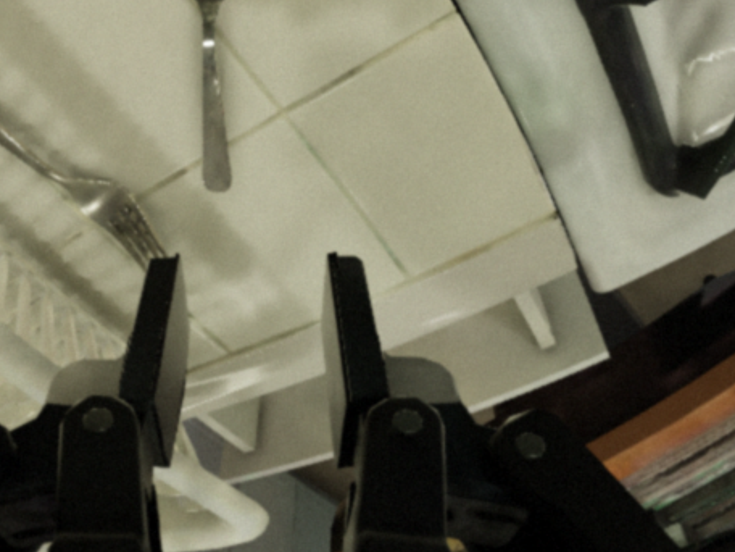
[INFO] farther of point (605, 333) and point (542, 13): Point (605, 333)
[INFO] farther target (point (18, 393), point (308, 430)): Point (308, 430)
[INFO] extra camera distance point (716, 230) compared to point (73, 171): 4.8 cm
[INFO] straight-line distance point (308, 430) to point (537, 136): 39.3 cm
[INFO] depth to point (537, 136): 25.4 cm
[INFO] distance between point (542, 13) and point (716, 230): 16.2 cm
